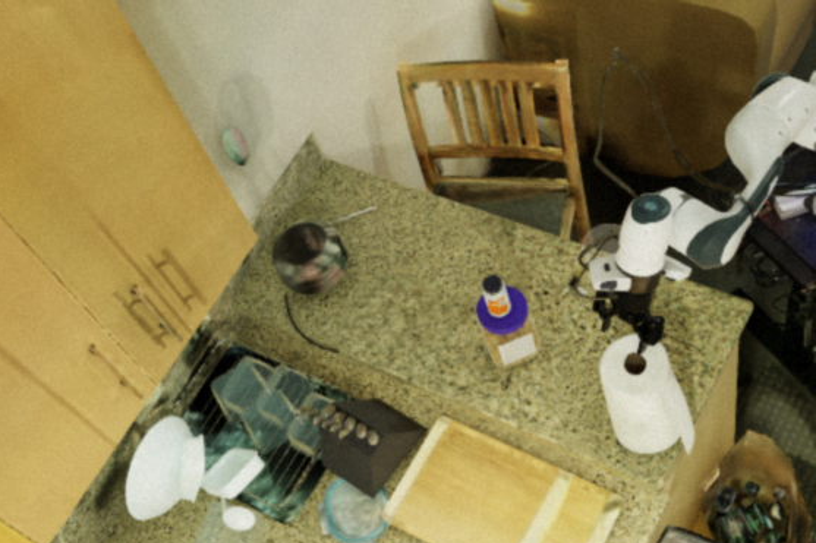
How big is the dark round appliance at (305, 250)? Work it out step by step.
Physical size ≈ 19.0 cm
Opposite edges: (288, 225), (330, 288)
Size in pixels = sqrt((330 - 288)^2 + (288 - 225)^2) = 76 px
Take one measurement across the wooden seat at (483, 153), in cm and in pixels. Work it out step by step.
Physical size ≈ 46.7 cm
Opposite edges: (419, 162), (575, 141)
Size in pixels = sqrt((575 - 419)^2 + (162 - 141)^2) = 157 px
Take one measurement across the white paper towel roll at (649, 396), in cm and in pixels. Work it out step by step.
Physical size ≈ 15.1 cm
Opposite edges: (608, 408), (681, 387)
Size in pixels = sqrt((681 - 608)^2 + (408 - 387)^2) = 76 px
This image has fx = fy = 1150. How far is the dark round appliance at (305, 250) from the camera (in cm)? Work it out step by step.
Distance = focal length * physical size / size in pixels = 1150 * 19.0 / 76 = 287.5 cm
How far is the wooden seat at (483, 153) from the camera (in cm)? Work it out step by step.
Distance = focal length * physical size / size in pixels = 1150 * 46.7 / 157 = 342.1 cm
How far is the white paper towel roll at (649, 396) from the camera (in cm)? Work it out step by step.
Distance = focal length * physical size / size in pixels = 1150 * 15.1 / 76 = 228.5 cm
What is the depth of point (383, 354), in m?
2.770
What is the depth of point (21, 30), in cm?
171.3
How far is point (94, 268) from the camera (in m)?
2.040
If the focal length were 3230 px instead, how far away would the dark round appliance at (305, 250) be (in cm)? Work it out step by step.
Distance = focal length * physical size / size in pixels = 3230 * 19.0 / 76 = 807.5 cm
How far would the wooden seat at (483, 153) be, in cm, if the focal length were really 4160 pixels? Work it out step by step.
Distance = focal length * physical size / size in pixels = 4160 * 46.7 / 157 = 1237.4 cm
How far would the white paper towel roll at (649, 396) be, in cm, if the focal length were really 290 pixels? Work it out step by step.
Distance = focal length * physical size / size in pixels = 290 * 15.1 / 76 = 57.6 cm
